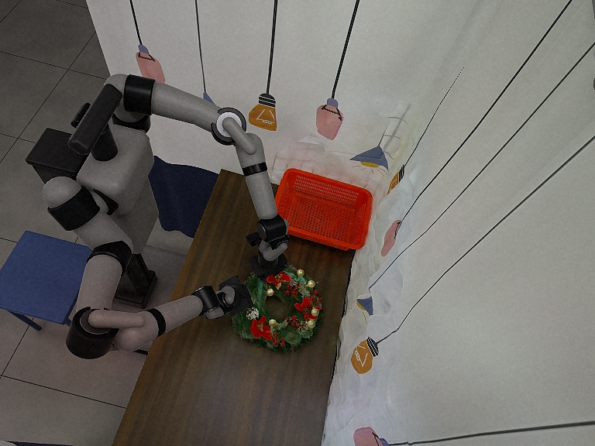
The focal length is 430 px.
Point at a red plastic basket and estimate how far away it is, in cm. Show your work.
Pixel: (362, 200)
Endpoints: (313, 241), (331, 179)
Size in the image = √((331 − 313)² + (241 − 179)²) = 65 px
Real size ≈ 24.0 cm
Depth = focal length × real size ÷ size in the image = 430 × 24.0 ÷ 65 = 158.8 cm
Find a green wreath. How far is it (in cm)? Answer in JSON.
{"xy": [295, 337], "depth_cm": 133.5}
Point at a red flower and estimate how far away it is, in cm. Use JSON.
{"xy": [259, 329], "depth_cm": 131.9}
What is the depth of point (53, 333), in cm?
200.4
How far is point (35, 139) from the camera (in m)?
2.498
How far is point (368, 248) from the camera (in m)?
1.376
